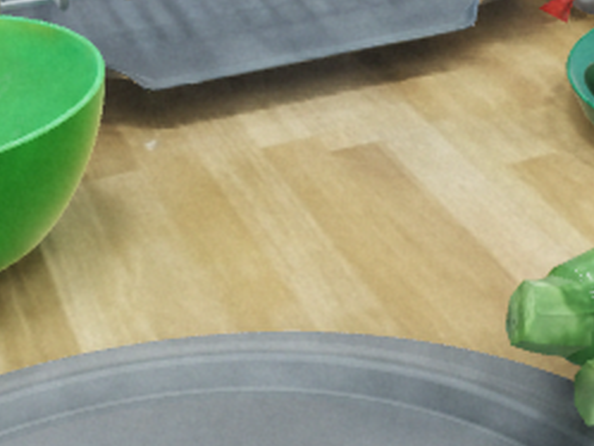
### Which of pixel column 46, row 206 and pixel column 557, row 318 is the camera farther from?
pixel column 46, row 206

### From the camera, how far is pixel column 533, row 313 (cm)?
roughly 41.0 cm

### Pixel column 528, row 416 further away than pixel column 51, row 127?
no

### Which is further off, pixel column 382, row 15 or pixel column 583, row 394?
pixel column 382, row 15

